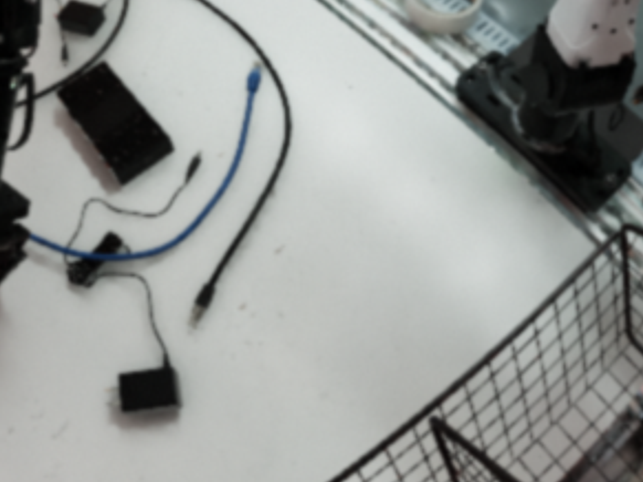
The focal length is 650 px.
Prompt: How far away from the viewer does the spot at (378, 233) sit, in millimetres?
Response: 613

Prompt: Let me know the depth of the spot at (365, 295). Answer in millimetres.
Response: 588

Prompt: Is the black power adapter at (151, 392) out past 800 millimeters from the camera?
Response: No.

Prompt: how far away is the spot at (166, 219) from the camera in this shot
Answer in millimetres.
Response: 623

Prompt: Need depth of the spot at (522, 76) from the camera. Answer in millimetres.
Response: 567

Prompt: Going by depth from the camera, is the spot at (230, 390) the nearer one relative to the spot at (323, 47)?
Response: Yes.

